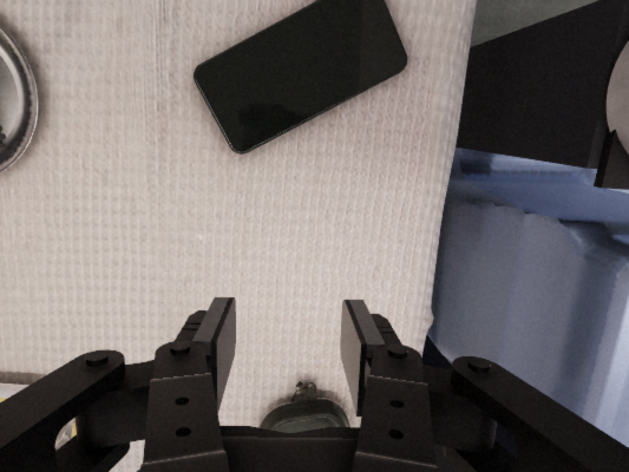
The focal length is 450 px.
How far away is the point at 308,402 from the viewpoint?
0.415m

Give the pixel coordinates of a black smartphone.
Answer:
(332,69)

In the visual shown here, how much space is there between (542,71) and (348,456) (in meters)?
0.500

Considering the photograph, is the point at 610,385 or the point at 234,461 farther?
the point at 610,385

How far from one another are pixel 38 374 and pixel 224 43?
0.339m

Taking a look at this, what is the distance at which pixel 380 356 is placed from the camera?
112mm

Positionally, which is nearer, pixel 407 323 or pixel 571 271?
pixel 407 323

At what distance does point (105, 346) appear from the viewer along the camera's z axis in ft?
1.320

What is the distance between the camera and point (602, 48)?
38.8 cm

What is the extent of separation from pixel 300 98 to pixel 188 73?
9.0 cm

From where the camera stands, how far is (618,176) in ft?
1.289

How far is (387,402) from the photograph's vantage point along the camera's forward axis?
0.084m

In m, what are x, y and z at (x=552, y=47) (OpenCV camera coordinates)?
(0.237, -0.187, 0.457)

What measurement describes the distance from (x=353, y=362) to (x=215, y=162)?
273mm

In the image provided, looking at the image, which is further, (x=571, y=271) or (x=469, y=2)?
(x=571, y=271)

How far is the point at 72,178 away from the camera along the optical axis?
36.3cm

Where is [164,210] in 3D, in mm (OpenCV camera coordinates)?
(-127, -21, 375)

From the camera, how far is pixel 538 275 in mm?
507
